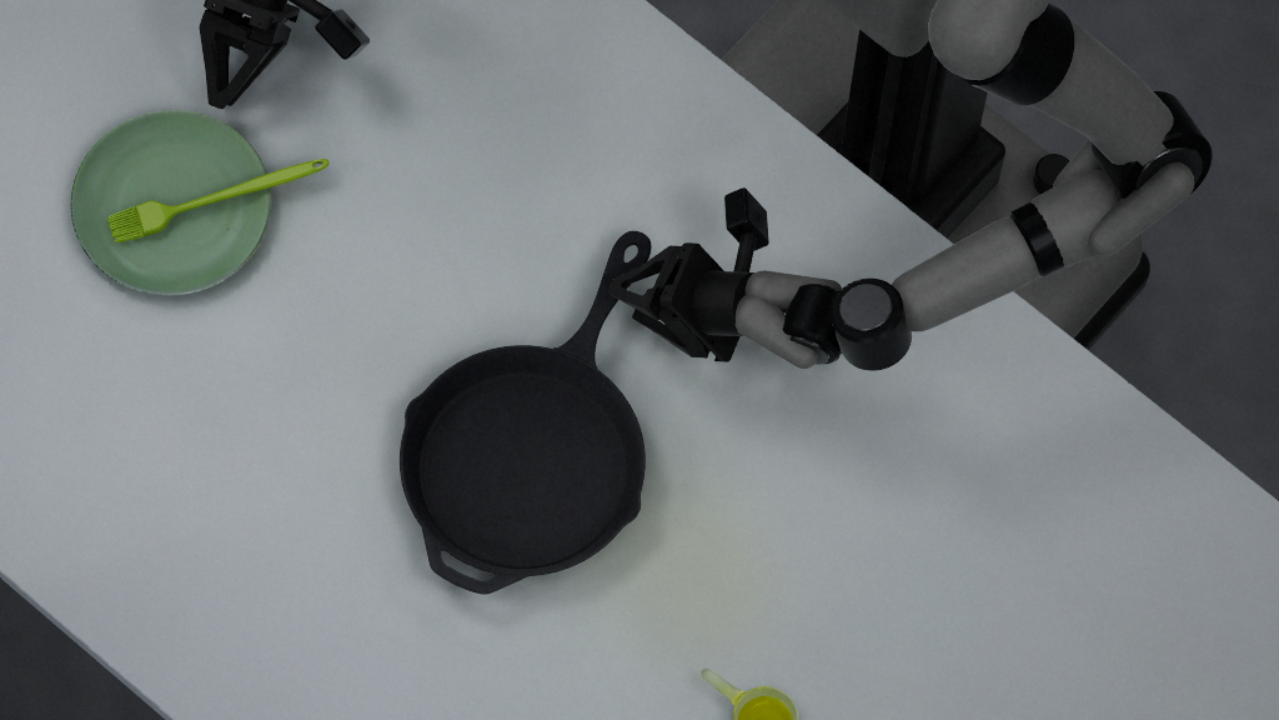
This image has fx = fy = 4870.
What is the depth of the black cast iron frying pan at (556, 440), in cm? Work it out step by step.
Physical size ~ 20.2 cm
Opposite edges: (497, 347), (631, 522)
Size in the image = sqrt((631 - 497)**2 + (522 - 347)**2) = 220 px
Distance from the camera = focal length * physical size / size in the image = 4870 * 20.2 / 220 = 447.2 cm
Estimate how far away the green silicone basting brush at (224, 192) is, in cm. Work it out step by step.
Physical size ~ 20.6 cm
Opposite edges: (111, 230), (327, 159)
Size in the image = sqrt((327 - 111)**2 + (230 - 159)**2) = 227 px
Distance from the camera = focal length * physical size / size in the image = 4870 * 20.6 / 227 = 441.9 cm
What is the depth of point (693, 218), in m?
4.437
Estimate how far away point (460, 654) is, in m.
4.281
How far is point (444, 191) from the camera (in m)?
4.441
